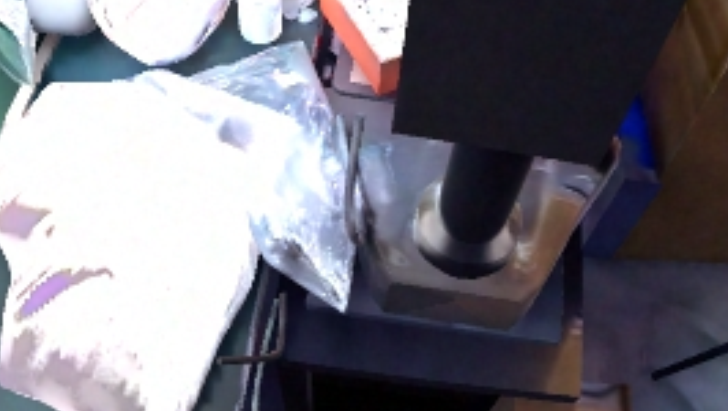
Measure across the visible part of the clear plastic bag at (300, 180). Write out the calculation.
Real size ≈ 13.0 cm
Edges: (246, 202), (341, 164)
Size in the image = √((341 - 246)² + (202 - 164)²) = 102 px
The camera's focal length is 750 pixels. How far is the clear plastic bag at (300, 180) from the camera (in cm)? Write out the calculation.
Depth = focal length × real size / size in the image = 750 × 13.0 / 102 = 95.6 cm
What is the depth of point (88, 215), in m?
0.864
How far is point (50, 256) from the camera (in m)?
0.847
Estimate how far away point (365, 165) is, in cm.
94.6
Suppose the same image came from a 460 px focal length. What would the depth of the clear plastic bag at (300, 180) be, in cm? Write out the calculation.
Depth = focal length × real size / size in the image = 460 × 13.0 / 102 = 58.6 cm
